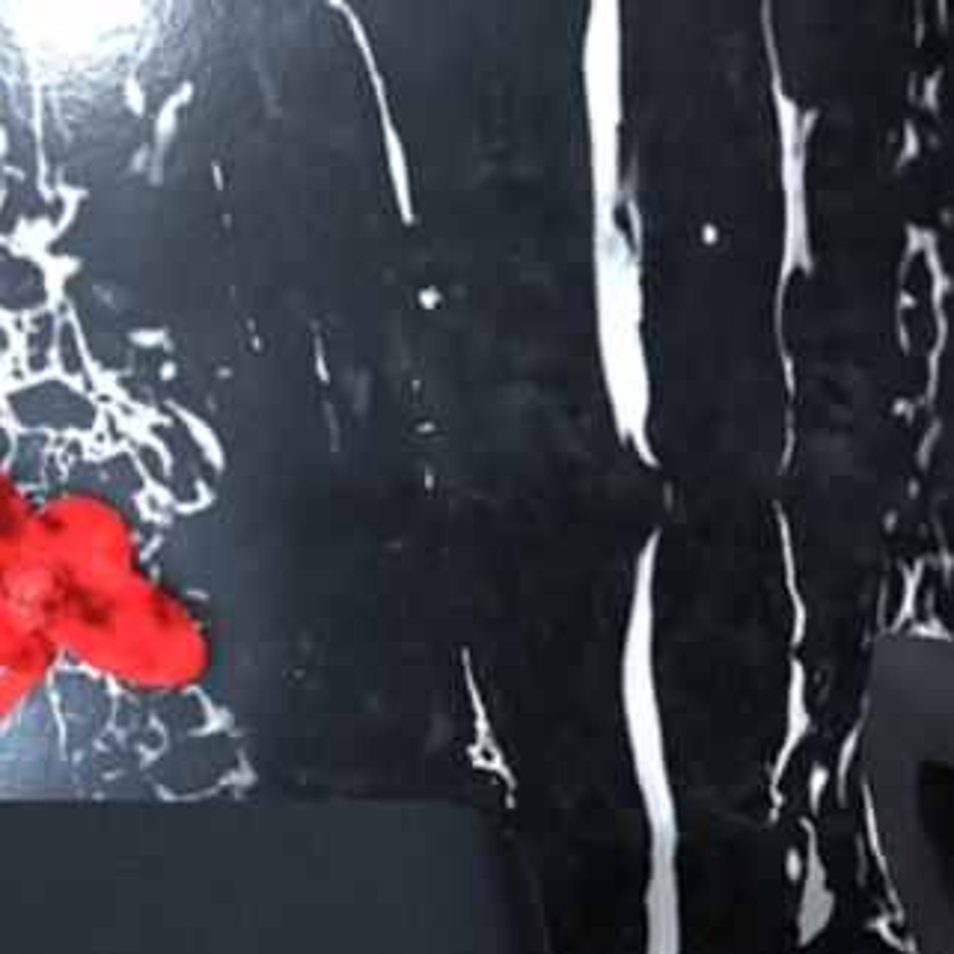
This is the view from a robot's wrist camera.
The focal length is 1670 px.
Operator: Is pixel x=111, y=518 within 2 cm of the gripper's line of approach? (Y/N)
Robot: N
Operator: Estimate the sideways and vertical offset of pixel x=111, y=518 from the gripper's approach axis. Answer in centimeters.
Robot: left 4.3, then down 2.9
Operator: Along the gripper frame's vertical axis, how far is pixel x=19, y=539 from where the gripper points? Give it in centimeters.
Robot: down 3.0
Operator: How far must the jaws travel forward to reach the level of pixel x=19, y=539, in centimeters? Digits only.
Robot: 11.0
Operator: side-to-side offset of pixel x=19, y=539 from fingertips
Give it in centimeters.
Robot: left 5.7
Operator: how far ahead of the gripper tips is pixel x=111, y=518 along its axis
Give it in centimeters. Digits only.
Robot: 11.6
